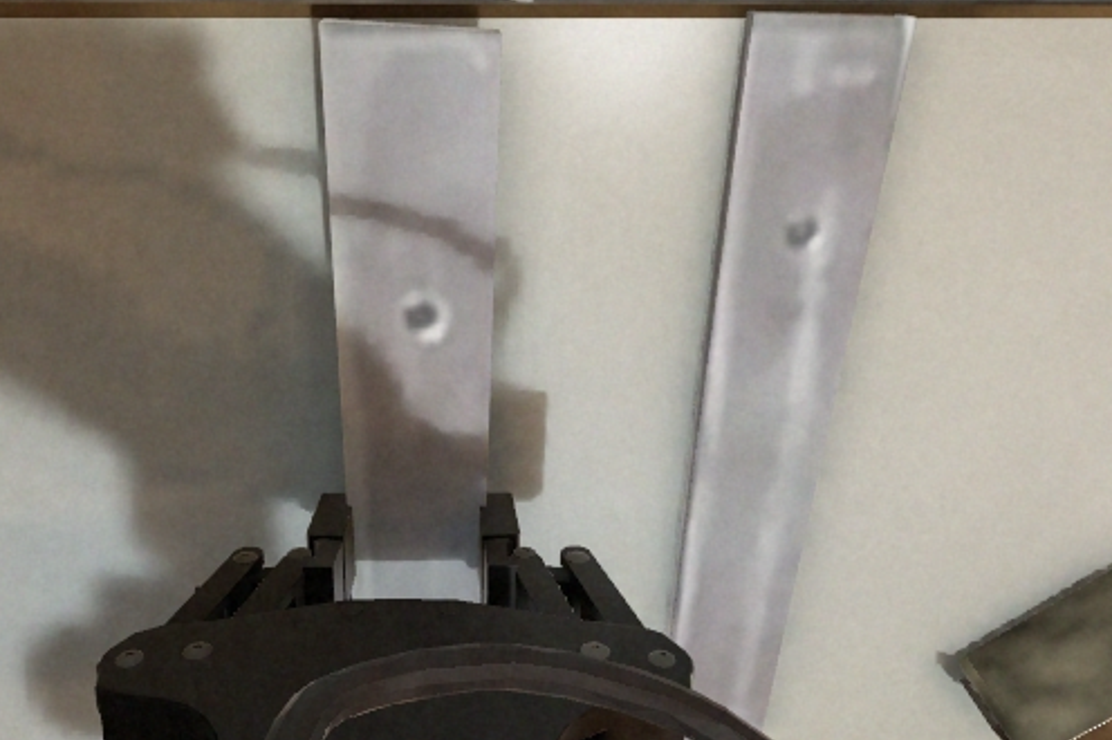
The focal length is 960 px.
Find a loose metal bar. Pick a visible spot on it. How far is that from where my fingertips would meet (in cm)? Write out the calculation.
Where the fingertips would meet: pixel (417, 535), depth: about 21.0 cm
Loose metal bar: pixel (727, 593), depth: about 23.5 cm
Forward = object depth - fingertip depth = 23.5 - 21.0 = 2.5 cm
Right of the fingertips: about 7.5 cm
Down from the fingertips: about 1.9 cm
Distance = sqrt(forward^2 + right^2 + down^2) = sqrt(2.5^2 + 7.5^2 + 1.9^2) = 8.1 cm
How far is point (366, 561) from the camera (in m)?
0.209
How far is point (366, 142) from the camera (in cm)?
17.1
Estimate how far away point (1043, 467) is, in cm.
22.6
